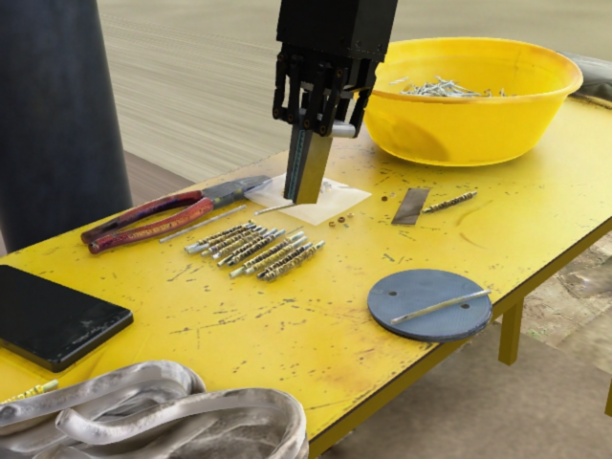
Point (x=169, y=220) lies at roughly 605 millimetres from the camera.
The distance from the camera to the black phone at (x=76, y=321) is 476 millimetres.
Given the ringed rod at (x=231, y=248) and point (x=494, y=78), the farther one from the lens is point (x=494, y=78).
